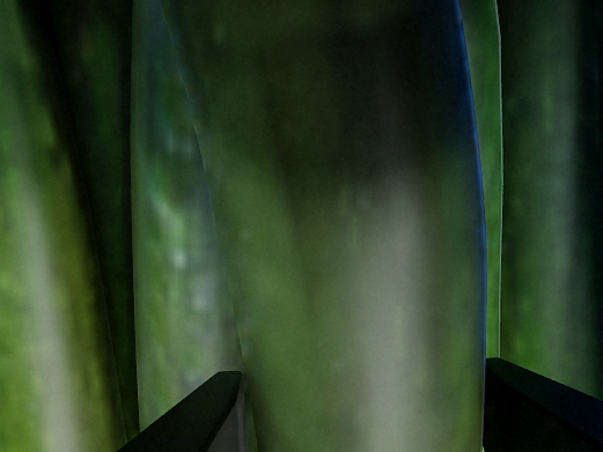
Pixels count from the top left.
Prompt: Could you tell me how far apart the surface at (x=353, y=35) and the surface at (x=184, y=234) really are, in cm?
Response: 7.8 centimeters

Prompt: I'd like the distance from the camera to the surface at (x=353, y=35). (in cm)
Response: 6.7 centimeters

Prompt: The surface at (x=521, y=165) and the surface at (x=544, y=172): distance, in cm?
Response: 0.6 centimeters

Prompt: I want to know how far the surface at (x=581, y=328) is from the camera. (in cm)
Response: 16.8 centimeters

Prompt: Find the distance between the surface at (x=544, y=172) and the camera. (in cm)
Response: 15.7 centimeters

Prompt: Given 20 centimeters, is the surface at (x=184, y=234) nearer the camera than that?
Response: yes

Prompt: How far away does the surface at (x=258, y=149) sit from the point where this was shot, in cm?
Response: 7.3 centimeters

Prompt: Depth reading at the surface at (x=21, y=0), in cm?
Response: 14.0 centimeters

